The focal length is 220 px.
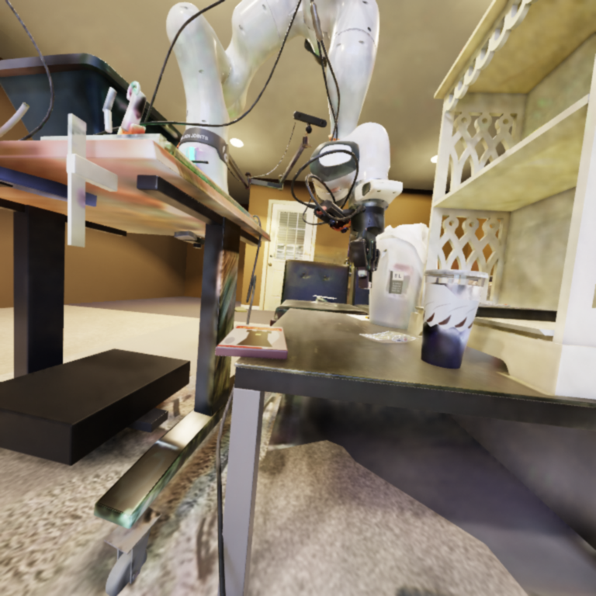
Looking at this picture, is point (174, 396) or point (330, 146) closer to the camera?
point (330, 146)

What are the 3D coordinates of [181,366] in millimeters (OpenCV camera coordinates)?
(-454, 269, 842)

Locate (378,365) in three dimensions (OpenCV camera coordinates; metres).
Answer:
(0.126, 0.105, 0.337)

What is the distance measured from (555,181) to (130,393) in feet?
3.887

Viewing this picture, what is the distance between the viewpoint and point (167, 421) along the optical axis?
0.746m

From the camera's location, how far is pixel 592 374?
279 millimetres

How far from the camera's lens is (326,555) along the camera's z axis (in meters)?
0.403

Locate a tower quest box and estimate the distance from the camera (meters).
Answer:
(247, 344), 0.330 meters

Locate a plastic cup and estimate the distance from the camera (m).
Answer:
[456,308], 0.337 m

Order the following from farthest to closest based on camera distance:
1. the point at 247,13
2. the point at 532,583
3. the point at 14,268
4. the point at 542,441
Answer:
the point at 14,268, the point at 542,441, the point at 247,13, the point at 532,583

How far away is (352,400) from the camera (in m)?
0.289

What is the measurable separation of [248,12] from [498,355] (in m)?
0.920

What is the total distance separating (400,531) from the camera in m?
0.457

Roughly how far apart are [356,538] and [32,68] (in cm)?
122.6

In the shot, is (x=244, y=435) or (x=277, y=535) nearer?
(x=244, y=435)

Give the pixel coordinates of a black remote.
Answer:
(545, 315)

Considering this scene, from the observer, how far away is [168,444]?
1.585 ft

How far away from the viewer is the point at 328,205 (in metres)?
0.471

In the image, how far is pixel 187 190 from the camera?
428mm

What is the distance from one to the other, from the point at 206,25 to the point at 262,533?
1.117 metres

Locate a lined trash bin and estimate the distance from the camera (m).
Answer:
(410, 232), 0.664 m
